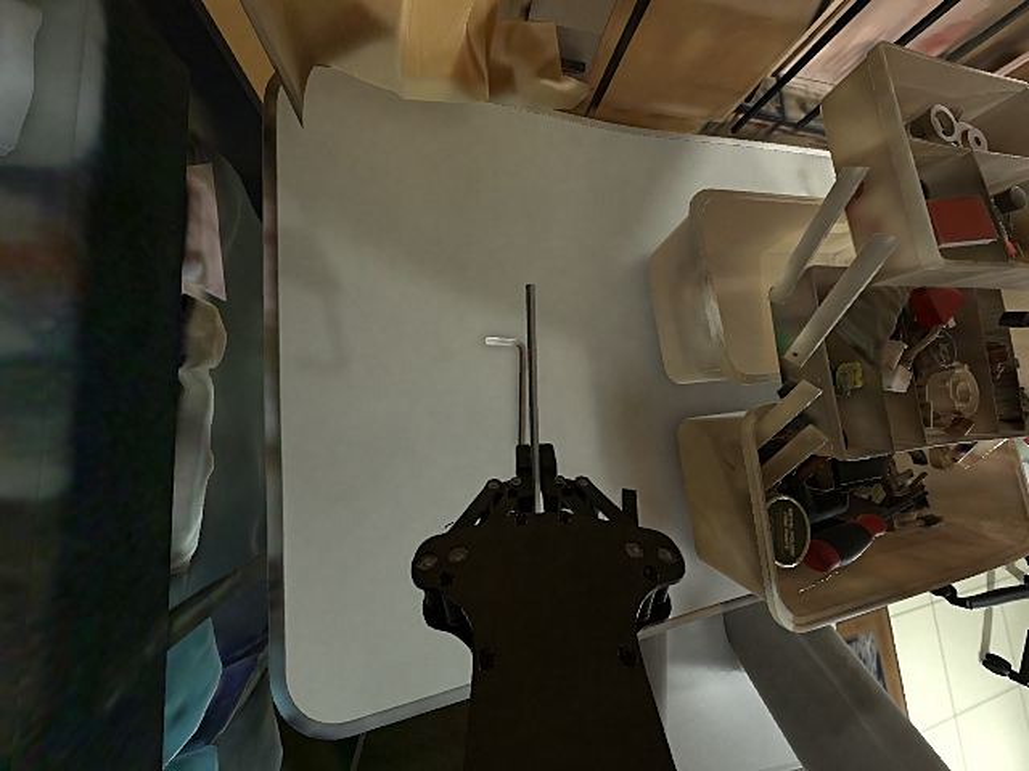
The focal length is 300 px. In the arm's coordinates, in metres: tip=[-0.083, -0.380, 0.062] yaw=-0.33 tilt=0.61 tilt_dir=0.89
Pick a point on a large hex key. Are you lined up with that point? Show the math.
Large hex key: at (523, 371)
Where the gripper would land if it went straight down: (497, 439)
Gap right in the picture ≈ 0.028 m
Gap up in the picture ≈ 0.066 m
Picture right, in the arm's axes = (cos(yaw), sin(yaw)) = (cos(-0.33), sin(-0.33)) = (0.946, -0.324)
Picture up, in the arm's axes = (-sin(yaw), cos(yaw)) = (0.324, 0.946)
Move = gap right * picture right + gap up * picture up = 0.028 * (0.946, -0.324) + 0.066 * (0.324, 0.946) = (0.048, 0.053) m
New position = tip + move = (-0.083, -0.380) + (0.048, 0.053) = (-0.035, -0.327) m
Distance to move = sqrt(0.048^2 + 0.053^2) = 0.072 m
Lined up (within 0.02 m)? 0.072 >= 0.02, so no
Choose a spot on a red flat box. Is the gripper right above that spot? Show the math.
Red flat box: at (947, 227)
Where the gripper would land if it went straight down: (497, 439)
Gap right in the picture ≈ 0.236 m
Gap up in the picture ≈ 0.122 m
Picture right, in the arm's axes = (cos(yaw), sin(yaw)) = (cos(-0.33), sin(-0.33)) = (0.946, -0.324)
Picture up, in the arm's axes = (-sin(yaw), cos(yaw)) = (0.324, 0.946)
Move = gap right * picture right + gap up * picture up = 0.236 * (0.946, -0.324) + 0.122 * (0.324, 0.946) = (0.263, 0.039) m
New position = tip + move = (-0.083, -0.380) + (0.263, 0.039) = (0.180, -0.341) m
Distance to move = sqrt(0.263^2 + 0.039^2) = 0.266 m
Lined up (within 0.02 m)? 0.266 >= 0.02, so no
